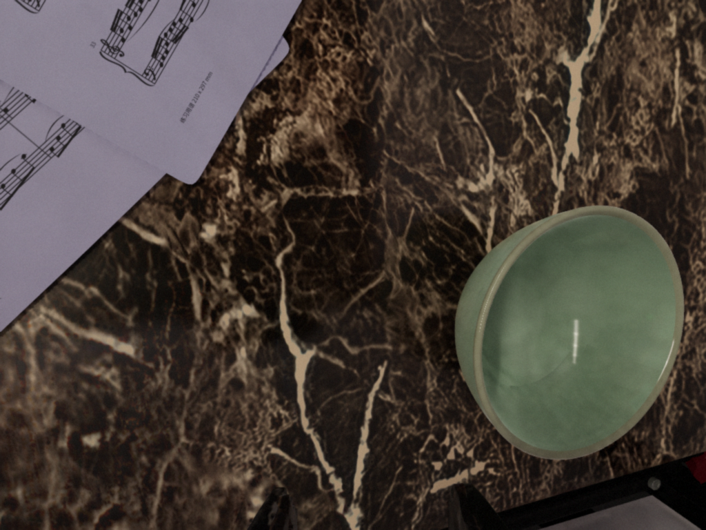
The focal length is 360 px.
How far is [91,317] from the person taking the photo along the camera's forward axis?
16.5 centimetres

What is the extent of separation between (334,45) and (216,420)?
0.644 feet

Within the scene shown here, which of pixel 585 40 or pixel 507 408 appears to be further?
pixel 585 40

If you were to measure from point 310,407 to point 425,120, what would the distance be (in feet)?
0.548

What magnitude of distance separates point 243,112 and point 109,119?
56 mm

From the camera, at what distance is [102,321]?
0.166 meters

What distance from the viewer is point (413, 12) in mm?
187

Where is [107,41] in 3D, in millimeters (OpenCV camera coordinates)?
(-103, -93, 152)

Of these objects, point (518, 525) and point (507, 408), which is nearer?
point (507, 408)

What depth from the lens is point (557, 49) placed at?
21.1cm

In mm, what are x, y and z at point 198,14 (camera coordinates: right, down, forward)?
(-68, -110, 160)

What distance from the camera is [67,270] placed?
160 mm

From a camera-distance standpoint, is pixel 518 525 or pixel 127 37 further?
pixel 518 525

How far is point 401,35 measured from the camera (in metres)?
0.187

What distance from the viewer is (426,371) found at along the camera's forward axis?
21.4 cm

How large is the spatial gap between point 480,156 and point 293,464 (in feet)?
0.656

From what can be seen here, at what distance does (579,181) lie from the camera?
0.226m
